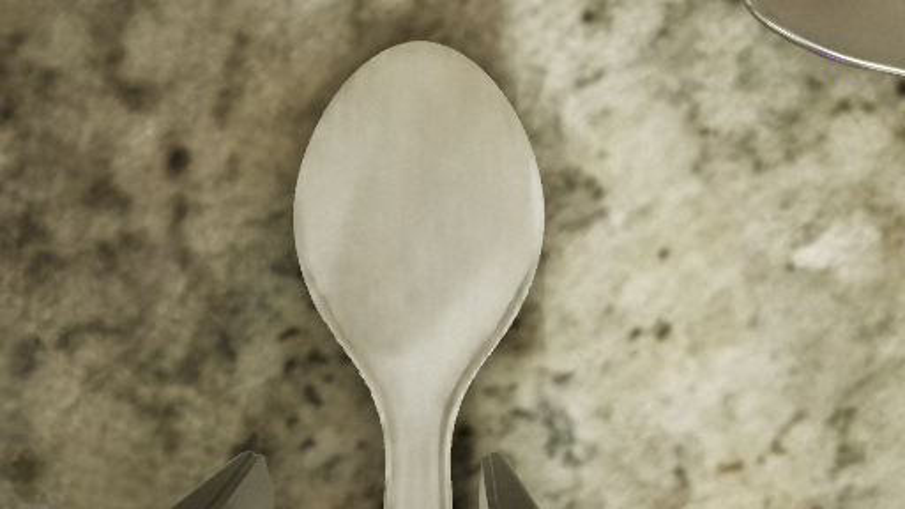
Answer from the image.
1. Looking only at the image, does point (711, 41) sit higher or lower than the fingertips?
Higher
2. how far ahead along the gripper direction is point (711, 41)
Around 5.7 cm
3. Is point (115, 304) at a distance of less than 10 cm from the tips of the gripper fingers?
Yes
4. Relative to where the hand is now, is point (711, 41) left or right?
Right
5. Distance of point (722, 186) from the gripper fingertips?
Around 6.8 cm
